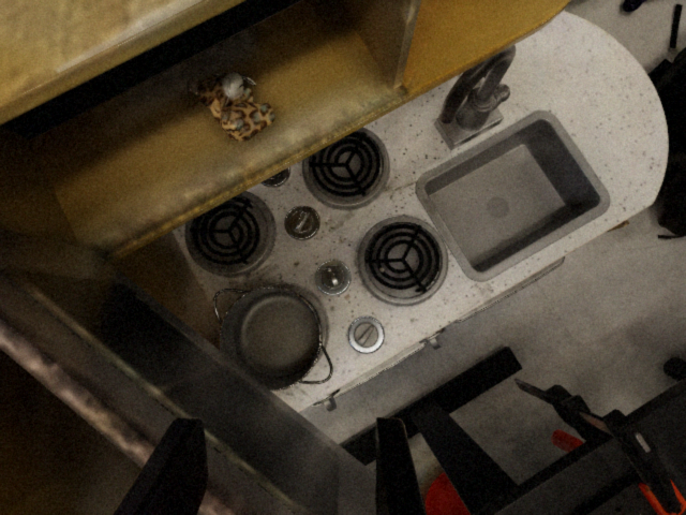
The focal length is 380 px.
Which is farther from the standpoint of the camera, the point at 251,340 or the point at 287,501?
the point at 251,340

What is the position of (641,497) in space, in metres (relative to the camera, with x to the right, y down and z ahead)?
(0.297, 0.238, 0.376)

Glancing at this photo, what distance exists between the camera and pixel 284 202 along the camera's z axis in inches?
22.75

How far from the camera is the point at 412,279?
0.553 m

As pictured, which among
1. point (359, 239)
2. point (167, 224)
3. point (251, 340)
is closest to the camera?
point (167, 224)

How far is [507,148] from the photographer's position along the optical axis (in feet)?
2.097

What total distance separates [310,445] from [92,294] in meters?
0.167

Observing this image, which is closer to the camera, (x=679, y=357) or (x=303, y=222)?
(x=303, y=222)

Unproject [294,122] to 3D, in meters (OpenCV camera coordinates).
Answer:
(-0.043, -0.119, 0.336)

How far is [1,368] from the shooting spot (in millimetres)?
198

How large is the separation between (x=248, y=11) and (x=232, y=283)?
35.2 cm

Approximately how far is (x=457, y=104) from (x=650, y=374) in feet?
3.673

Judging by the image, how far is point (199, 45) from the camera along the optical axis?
13.37 inches

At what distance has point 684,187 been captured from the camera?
105.1cm

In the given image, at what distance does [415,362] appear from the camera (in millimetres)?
1094

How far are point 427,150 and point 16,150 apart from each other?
49.1cm

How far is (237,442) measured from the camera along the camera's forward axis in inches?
7.44
